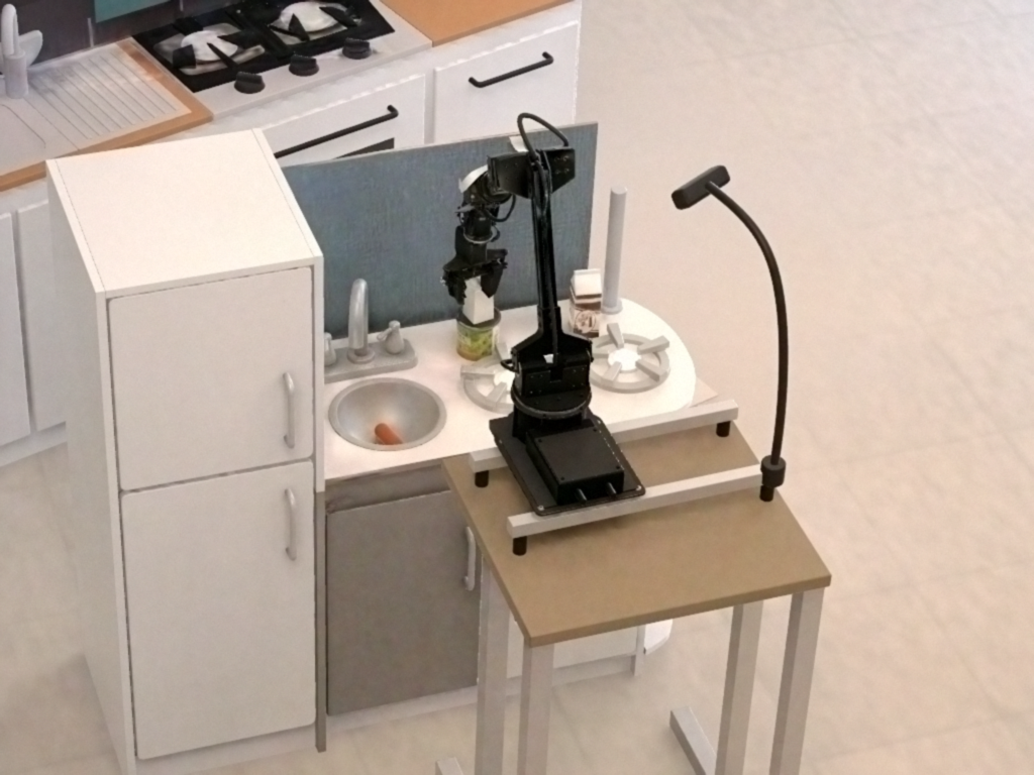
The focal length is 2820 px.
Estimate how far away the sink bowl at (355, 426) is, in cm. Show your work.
True size ≈ 16.4 cm
Edge pixels: (328, 414), (447, 414)
Size in pixels = 447 - 328 = 119 px
Distance from the camera = focal length * true size / size in pixels = 2820 * 16.4 / 119 = 388.6 cm
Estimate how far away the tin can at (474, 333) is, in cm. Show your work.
True size ≈ 6.0 cm
Edge pixels: (456, 333), (498, 333)
Size in pixels = 498 - 456 = 42 px
Distance from the camera = focal length * true size / size in pixels = 2820 * 6.0 / 42 = 402.9 cm
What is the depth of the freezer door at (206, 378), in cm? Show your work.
True size ≈ 25.9 cm
Edge pixels: (113, 394), (311, 362)
Size in pixels = sqrt((311 - 113)^2 + (394 - 362)^2) = 201 px
Distance from the camera = focal length * true size / size in pixels = 2820 * 25.9 / 201 = 363.4 cm
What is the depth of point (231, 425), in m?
3.647
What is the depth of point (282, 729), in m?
4.008
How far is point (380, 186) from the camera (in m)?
3.884
